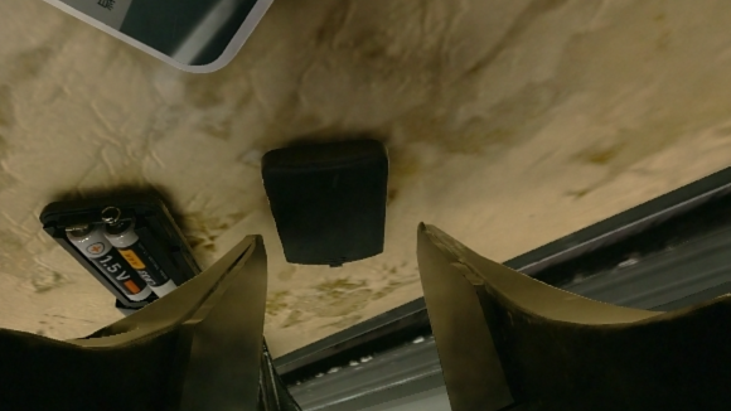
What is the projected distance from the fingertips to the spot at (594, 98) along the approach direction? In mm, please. Approx. 13 mm.
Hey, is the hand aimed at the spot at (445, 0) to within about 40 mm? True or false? False.
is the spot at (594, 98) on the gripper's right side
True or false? True.
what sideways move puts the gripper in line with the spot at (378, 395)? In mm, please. Right: 38 mm.
